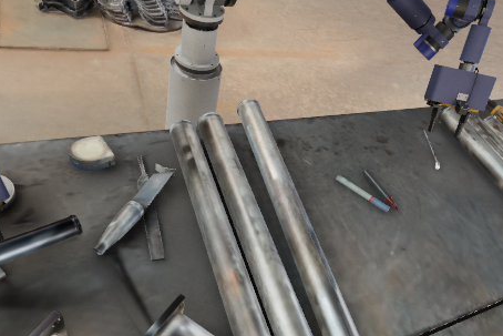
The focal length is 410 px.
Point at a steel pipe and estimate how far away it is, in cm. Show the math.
Location: (275, 295)
Edges: (260, 297), (291, 284)
Size in the image = √((291 - 260)² + (297 - 284)²) = 34 px
Actual size ≈ 5.4 cm
Depth = focal length · actual size / size in the image = 410 · 5.4 / 34 = 65.1 cm
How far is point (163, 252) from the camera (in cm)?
69.8
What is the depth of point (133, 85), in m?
2.408
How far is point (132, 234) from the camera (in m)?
0.712
